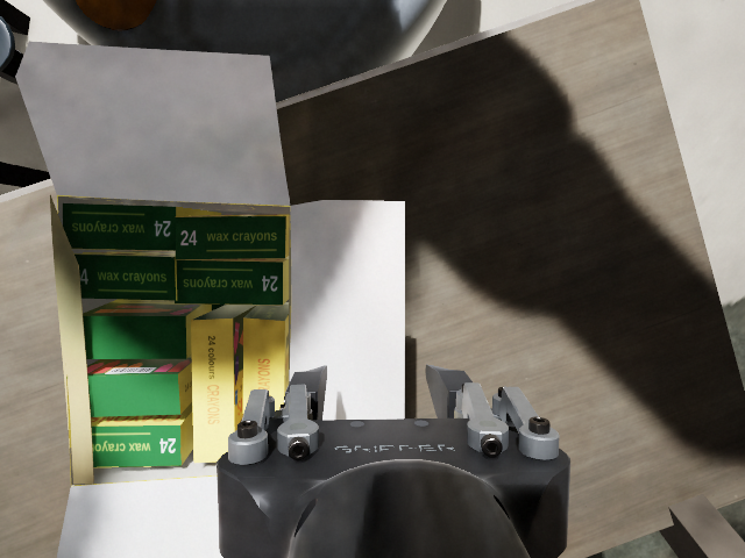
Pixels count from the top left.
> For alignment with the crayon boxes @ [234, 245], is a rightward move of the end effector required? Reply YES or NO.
NO
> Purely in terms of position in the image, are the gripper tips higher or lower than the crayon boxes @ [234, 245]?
lower
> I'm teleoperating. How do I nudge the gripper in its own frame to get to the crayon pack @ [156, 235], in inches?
left by 5.3, up by 2.8, forward by 2.2
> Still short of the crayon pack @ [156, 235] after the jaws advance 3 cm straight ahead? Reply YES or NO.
YES
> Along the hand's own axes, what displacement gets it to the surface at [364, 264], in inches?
left by 0.2, up by 2.1, forward by 0.7
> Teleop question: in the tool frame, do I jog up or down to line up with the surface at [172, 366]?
down
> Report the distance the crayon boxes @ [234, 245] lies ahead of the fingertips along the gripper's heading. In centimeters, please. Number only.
5.4
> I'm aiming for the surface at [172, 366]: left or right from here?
left
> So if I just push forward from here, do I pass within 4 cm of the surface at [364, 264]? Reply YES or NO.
NO
